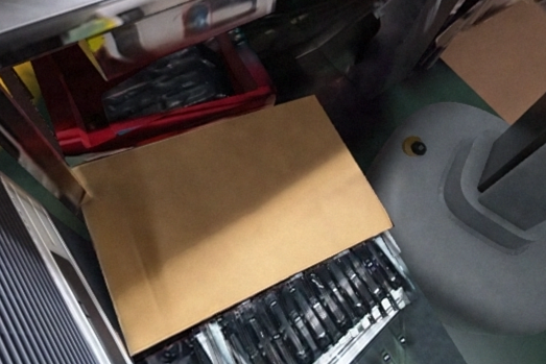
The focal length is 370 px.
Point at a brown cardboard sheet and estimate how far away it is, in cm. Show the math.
Position in the image: (235, 205)
Opposite edges: (99, 262), (343, 142)
Size in the image = √((343 − 99)² + (262 − 142)²) = 272 px
Real size ≈ 49.3 cm
Depth = focal length × real size ÷ size in the image = 370 × 49.3 ÷ 272 = 67.1 cm
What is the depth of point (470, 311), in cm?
79.9
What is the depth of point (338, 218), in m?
0.699
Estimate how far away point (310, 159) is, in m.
0.742
